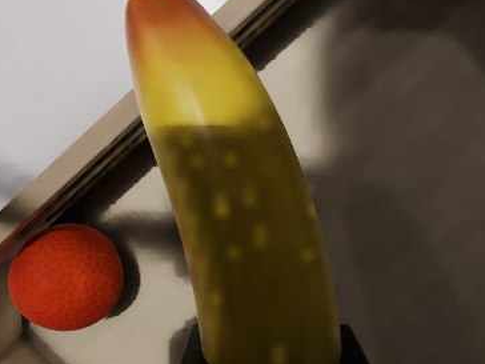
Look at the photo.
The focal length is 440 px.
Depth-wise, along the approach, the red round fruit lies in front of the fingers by 1.6 inches.
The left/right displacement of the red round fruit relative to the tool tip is 2.9 inches left.
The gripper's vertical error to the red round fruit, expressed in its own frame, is 0.4 inches up.
